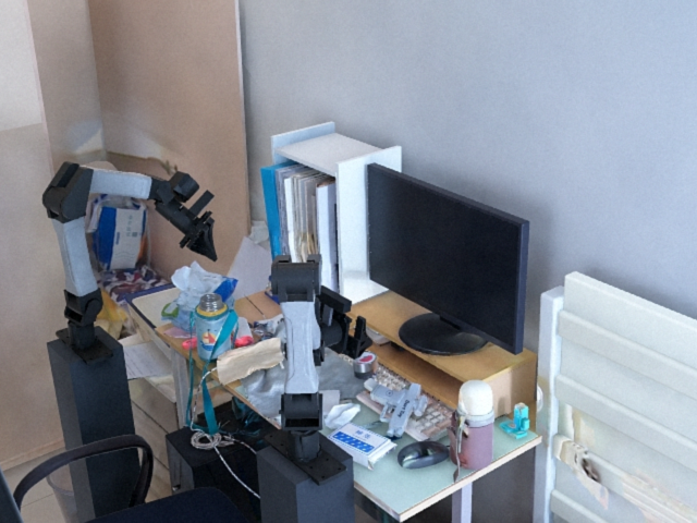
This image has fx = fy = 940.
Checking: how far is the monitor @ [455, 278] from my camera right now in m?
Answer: 2.08 m
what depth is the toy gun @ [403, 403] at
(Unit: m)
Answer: 2.08 m
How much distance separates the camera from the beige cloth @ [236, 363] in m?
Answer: 2.33 m
